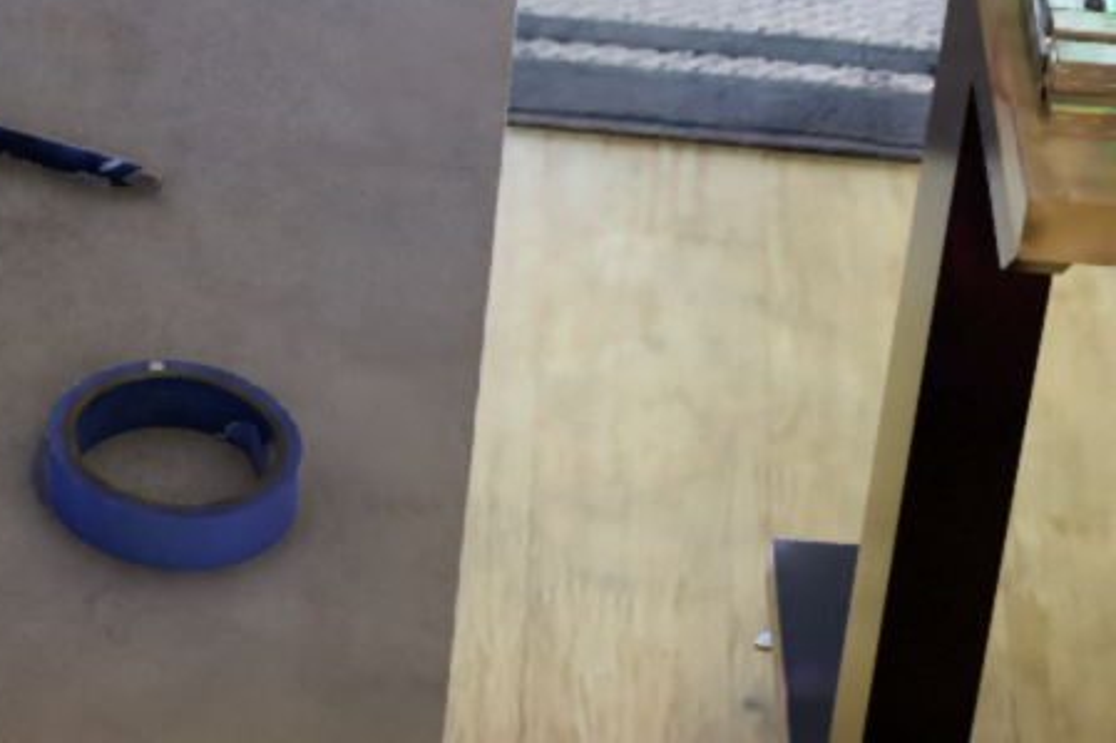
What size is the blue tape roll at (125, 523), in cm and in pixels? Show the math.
Actual size ≈ 9.3 cm
Opposite edges: (47, 456), (300, 474)
Apparent size = √((300 - 47)² + (474 - 456)²) = 254 px
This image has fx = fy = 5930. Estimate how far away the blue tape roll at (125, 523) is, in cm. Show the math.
Distance from the camera = focal length × actual size / apparent size = 5930 × 9.3 / 254 = 217.1 cm
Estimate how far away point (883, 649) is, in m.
2.804
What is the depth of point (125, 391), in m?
2.212
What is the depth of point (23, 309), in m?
2.283
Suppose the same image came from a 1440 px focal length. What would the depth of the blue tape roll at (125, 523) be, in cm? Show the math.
Distance from the camera = focal length × actual size / apparent size = 1440 × 9.3 / 254 = 52.7 cm
